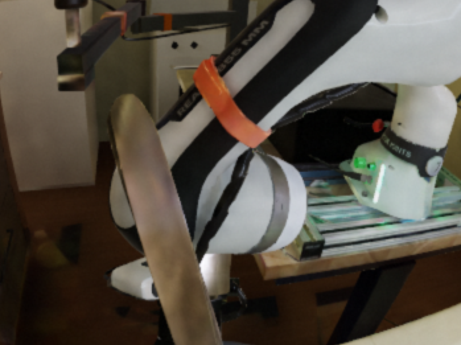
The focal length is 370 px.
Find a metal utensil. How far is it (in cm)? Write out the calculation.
Pixel: (164, 228)
Edge pixels: (174, 344), (215, 331)
Span in pixels = √((215 - 174)² + (344 - 331)²) = 43 px
Actual span ≈ 1.6 cm
Depth = focal length · actual span / span in pixels = 370 · 1.6 / 43 = 13.8 cm
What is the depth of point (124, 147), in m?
0.14
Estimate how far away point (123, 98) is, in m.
0.15
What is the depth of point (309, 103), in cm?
25.1
